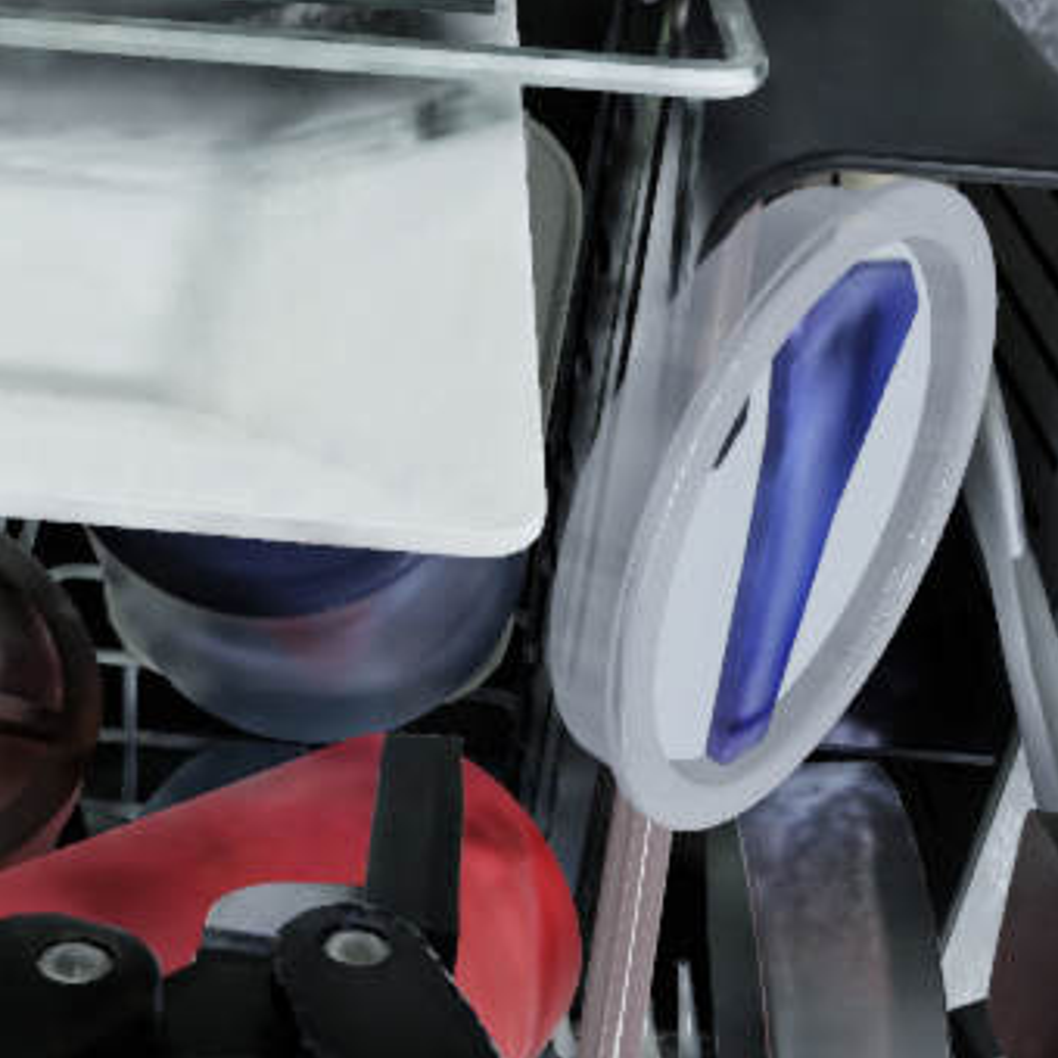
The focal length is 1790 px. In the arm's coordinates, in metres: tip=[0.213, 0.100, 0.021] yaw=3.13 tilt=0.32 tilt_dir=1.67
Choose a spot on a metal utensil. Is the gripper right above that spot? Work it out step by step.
Metal utensil: at (1000, 493)
Going straight down, the gripper lands at: (669, 519)
Offset right in the image ≈ 0.055 m
Offset up in the image ≈ -0.021 m
Image right, in the arm's axes = (cos(yaw), sin(yaw)) = (cos(3.13), sin(3.13)) = (-1.000, 0.012)
Image up, in the arm's axes = (-sin(yaw), cos(yaw)) = (-0.012, -1.000)
Move = offset right * image right + offset up * image up = 0.055 * (-1.000, 0.012) + (-0.021) * (-0.012, -1.000) = (-0.055, 0.022) m
Target = tip + move = (0.213, 0.100) + (-0.055, 0.022) = (0.158, 0.122) m
Length of the move = sqrt((-0.055)^2 + 0.022^2) = 0.059 m
Lined up (within 0.02 m)? 0.059 >= 0.02, so no
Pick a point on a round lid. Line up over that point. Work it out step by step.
Round lid: at (798, 477)
Going straight down, the gripper lands at: (669, 519)
Offset right in the image ≈ 0.018 m
Offset up in the image ≈ -0.003 m
Image right, in the arm's axes = (cos(yaw), sin(yaw)) = (cos(3.13), sin(3.13)) = (-1.000, 0.012)
Image up, in the arm's axes = (-sin(yaw), cos(yaw)) = (-0.012, -1.000)
Move = offset right * image right + offset up * image up = 0.018 * (-1.000, 0.012) + (-0.003) * (-0.012, -1.000) = (-0.018, 0.003) m
Target = tip + move = (0.213, 0.100) + (-0.018, 0.003) = (0.195, 0.103) m
Length of the move = sqrt((-0.018)^2 + 0.003^2) = 0.018 m
Lined up before the move (within 0.02 m)? 0.018 < 0.02, so yes
